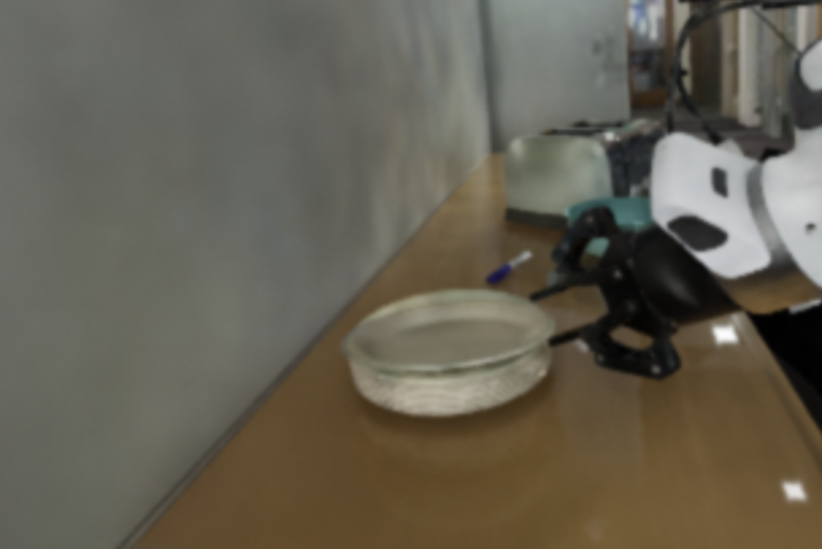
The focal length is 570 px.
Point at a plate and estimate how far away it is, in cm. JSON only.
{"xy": [401, 339], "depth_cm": 63.8}
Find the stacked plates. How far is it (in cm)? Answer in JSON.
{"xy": [382, 393], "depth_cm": 56.4}
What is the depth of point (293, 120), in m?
0.820
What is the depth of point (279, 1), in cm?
80.2
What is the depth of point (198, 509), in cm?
47.6
